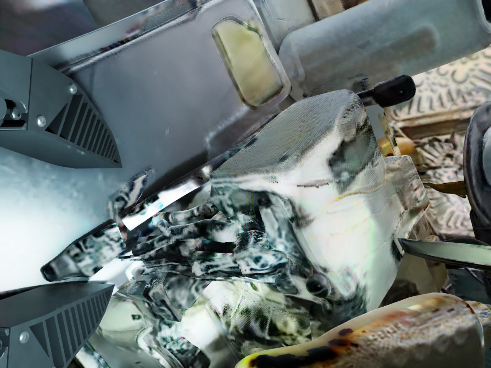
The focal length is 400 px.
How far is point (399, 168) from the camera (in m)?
0.174
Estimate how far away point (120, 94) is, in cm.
19.7
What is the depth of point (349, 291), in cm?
12.6
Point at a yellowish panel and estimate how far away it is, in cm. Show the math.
Location: (262, 89)
Opposite edges: (226, 20), (267, 102)
Span in pixels = √((267 − 226)² + (102 − 20)²) = 92 px
True span ≈ 5.3 cm
Distance from the camera = focal length × true span ÷ span in pixels = 400 × 5.3 ÷ 92 = 23.0 cm
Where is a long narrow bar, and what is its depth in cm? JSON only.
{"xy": [475, 255], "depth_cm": 13.3}
